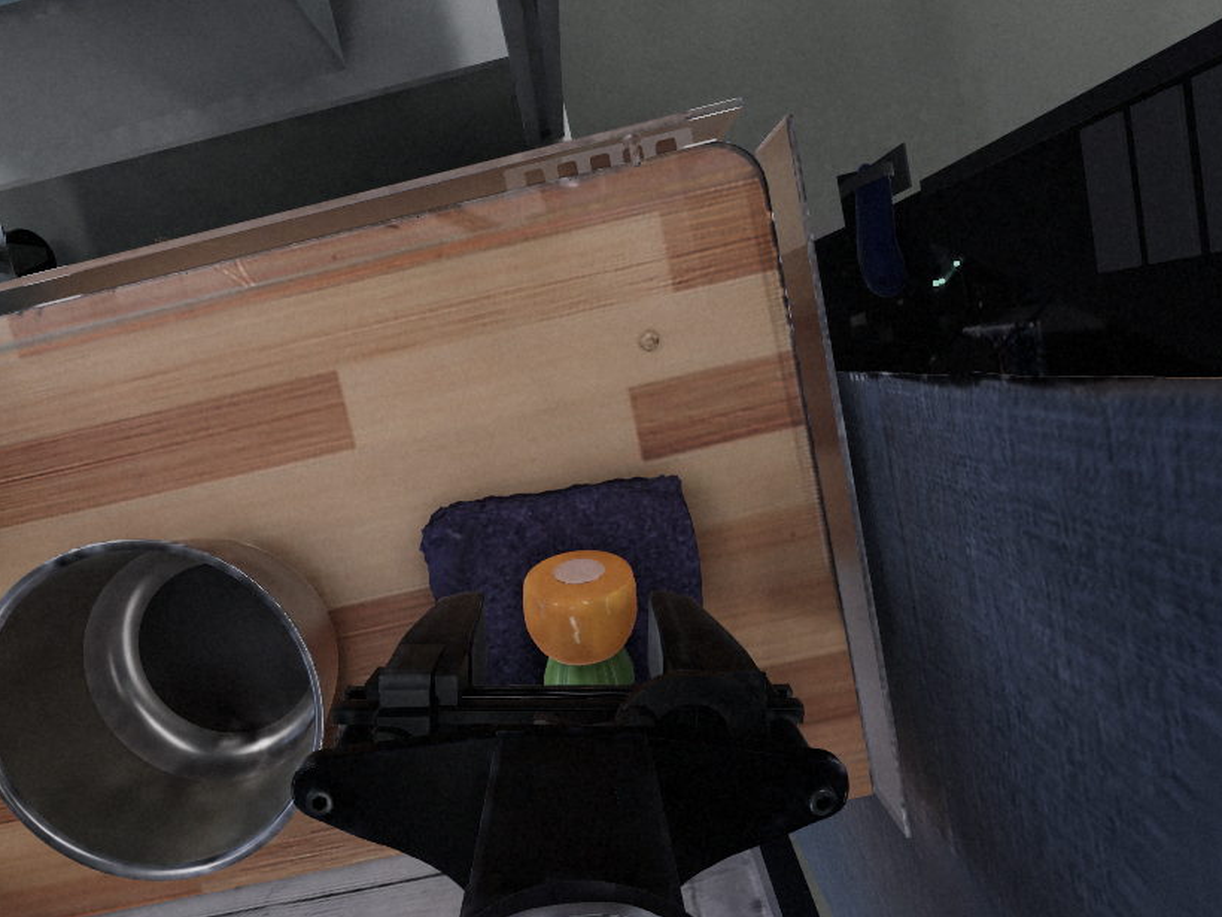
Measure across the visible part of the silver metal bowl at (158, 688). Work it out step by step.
Actual span ≈ 11.6 cm
Edge pixels: (152, 539), (152, 881)
Apparent span = 881 - 539 = 342 px
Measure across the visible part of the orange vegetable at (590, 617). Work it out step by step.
Actual span ≈ 3.6 cm
Edge pixels: (524, 617), (636, 617)
Apparent span = 636 - 524 = 112 px
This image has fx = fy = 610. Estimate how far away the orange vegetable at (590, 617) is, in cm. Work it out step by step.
Distance from the camera = focal length · actual span / apparent span = 610 · 3.6 / 112 = 19.6 cm
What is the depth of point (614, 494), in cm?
21.8
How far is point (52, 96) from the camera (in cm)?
47.4
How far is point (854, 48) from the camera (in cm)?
71.0
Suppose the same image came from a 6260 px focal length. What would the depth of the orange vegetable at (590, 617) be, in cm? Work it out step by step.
Distance from the camera = focal length · actual span / apparent span = 6260 · 3.6 / 112 = 201.2 cm
